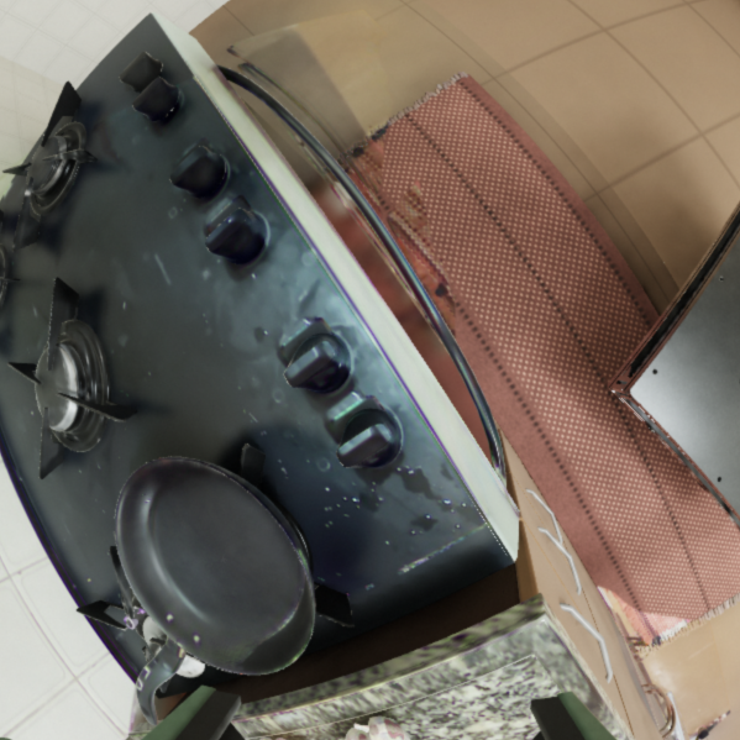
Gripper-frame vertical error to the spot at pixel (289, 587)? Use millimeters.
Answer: Down 29 mm.
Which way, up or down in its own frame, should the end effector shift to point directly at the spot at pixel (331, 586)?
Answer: Down.
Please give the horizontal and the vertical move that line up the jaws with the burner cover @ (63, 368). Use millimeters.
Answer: Left 333 mm, then up 147 mm.
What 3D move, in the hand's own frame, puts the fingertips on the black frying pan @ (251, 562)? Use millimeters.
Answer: Left 111 mm, then down 12 mm, then forward 191 mm.
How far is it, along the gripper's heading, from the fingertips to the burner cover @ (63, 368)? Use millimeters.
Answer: About 207 mm.
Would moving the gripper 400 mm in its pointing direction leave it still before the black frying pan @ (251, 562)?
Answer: No.
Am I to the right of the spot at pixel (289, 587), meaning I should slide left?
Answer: Yes.
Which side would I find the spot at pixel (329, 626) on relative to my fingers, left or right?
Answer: Left.
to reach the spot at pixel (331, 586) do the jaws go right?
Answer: No.
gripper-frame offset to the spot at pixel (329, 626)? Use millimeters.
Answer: Left 61 mm, then down 83 mm, then forward 239 mm.
